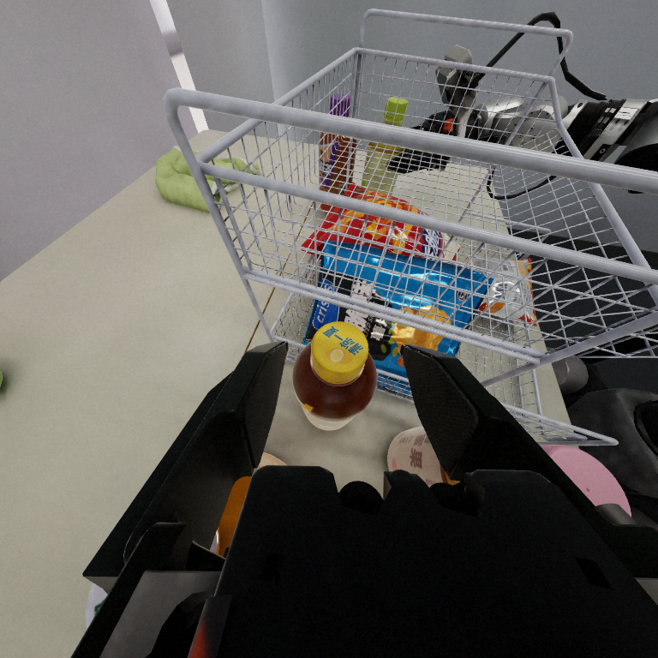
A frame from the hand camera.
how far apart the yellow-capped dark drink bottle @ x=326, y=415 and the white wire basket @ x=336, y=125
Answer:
Approximately 0.128 m
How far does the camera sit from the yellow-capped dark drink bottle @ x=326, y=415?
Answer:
Approximately 0.126 m
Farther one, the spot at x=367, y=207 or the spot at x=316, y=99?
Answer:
The spot at x=316, y=99
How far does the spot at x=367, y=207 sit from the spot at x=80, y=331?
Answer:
Approximately 0.406 m
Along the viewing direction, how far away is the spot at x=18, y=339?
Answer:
Approximately 0.271 m
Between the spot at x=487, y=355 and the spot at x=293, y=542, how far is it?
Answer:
Approximately 0.346 m
